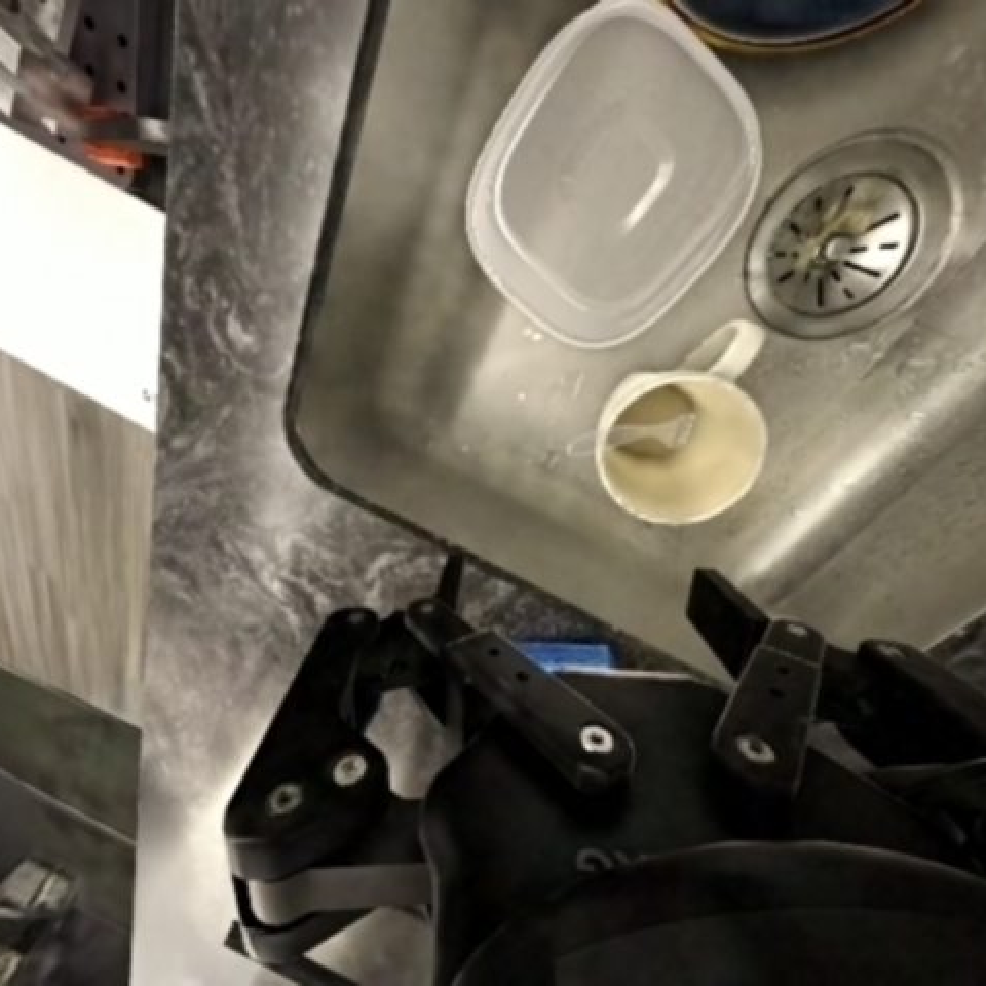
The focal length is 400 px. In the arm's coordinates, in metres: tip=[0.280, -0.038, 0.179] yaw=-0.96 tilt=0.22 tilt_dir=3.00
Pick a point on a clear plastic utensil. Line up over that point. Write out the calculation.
Clear plastic utensil: at (598, 444)
Going straight down, the gripper lands at: (570, 435)
Error right in the image ~ 0.012 m
Error up in the image ~ 0.029 m, after correcting for the viewing angle (in raw pixels, the point is below the landing spot)
Image right, in the arm's axes = (cos(yaw), sin(yaw)) = (cos(-0.96), sin(-0.96)) = (0.574, -0.819)
Image up, in the arm's axes = (-sin(yaw), cos(yaw)) = (0.819, 0.574)
Move = error right * image right + error up * image up = 0.012 * (0.574, -0.819) + 0.029 * (0.819, 0.574) = (0.031, 0.007) m
New position = tip + move = (0.280, -0.038) + (0.031, 0.007) = (0.311, -0.031) m
Length of the move = sqrt(0.031**2 + 0.007**2) = 0.032 m
Already lined up (within 0.02 m)? 0.032 >= 0.02, so no
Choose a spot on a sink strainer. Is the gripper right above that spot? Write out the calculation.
Sink strainer: at (812, 259)
Going straight down, the gripper lands at: (570, 435)
Error right in the image ~ 0.158 m
Error up in the image ~ 0.138 m
Image right, in the arm's axes = (cos(yaw), sin(yaw)) = (cos(-0.96), sin(-0.96)) = (0.574, -0.819)
Image up, in the arm's axes = (-sin(yaw), cos(yaw)) = (0.819, 0.574)
Move = error right * image right + error up * image up = 0.158 * (0.574, -0.819) + 0.138 * (0.819, 0.574) = (0.204, -0.050) m
New position = tip + move = (0.280, -0.038) + (0.204, -0.050) = (0.484, -0.088) m
Length of the move = sqrt(0.204**2 + (-0.050)**2) = 0.210 m
Lined up (within 0.02 m)? 0.210 >= 0.02, so no
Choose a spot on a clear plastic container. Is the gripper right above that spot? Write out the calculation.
Clear plastic container: at (652, 101)
Going straight down, the gripper lands at: (570, 435)
Error right in the image ~ 0.019 m
Error up in the image ~ 0.203 m
Image right, in the arm's axes = (cos(yaw), sin(yaw)) = (cos(-0.96), sin(-0.96)) = (0.574, -0.819)
Image up, in the arm's axes = (-sin(yaw), cos(yaw)) = (0.819, 0.574)
Move = error right * image right + error up * image up = 0.019 * (0.574, -0.819) + 0.203 * (0.819, 0.574) = (0.177, 0.101) m
New position = tip + move = (0.280, -0.038) + (0.177, 0.101) = (0.457, 0.063) m
Length of the move = sqrt(0.177**2 + 0.101**2) = 0.204 m
Lined up (within 0.02 m)? 0.204 >= 0.02, so no
